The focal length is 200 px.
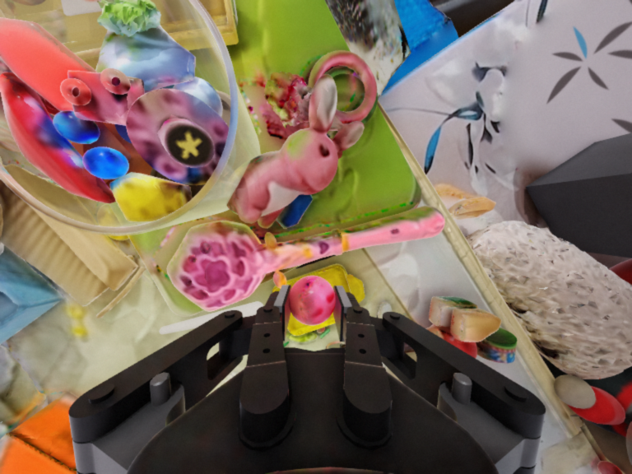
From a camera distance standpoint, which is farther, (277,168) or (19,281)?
(19,281)

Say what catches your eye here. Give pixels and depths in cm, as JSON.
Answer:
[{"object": "pink wand", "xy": [214, 253], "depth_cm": 18.2}, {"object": "pink rabbit", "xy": [302, 164], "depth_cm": 14.3}, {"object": "small pink ball", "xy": [313, 310], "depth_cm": 12.5}, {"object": "pink wheel", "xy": [193, 138], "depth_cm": 11.4}]

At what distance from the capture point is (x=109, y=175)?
0.121 meters

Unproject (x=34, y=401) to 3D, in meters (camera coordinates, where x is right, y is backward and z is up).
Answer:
(-0.374, -0.260, -0.219)

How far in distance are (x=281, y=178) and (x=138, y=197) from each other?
0.093m

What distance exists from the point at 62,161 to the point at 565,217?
620 millimetres

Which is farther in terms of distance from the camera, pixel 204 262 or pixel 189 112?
pixel 204 262

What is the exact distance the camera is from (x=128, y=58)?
0.403ft

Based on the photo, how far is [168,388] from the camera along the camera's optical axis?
62 millimetres

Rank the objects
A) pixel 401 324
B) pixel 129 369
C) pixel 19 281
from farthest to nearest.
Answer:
pixel 19 281
pixel 401 324
pixel 129 369

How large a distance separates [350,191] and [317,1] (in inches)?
7.27

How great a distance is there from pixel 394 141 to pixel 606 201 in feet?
1.122

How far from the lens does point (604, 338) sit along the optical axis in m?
0.240

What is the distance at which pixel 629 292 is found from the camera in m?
0.254

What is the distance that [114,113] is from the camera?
112mm

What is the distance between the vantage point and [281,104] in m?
0.160

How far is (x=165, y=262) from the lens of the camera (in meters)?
0.217

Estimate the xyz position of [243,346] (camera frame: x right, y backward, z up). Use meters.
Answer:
(-0.036, -0.098, -0.055)
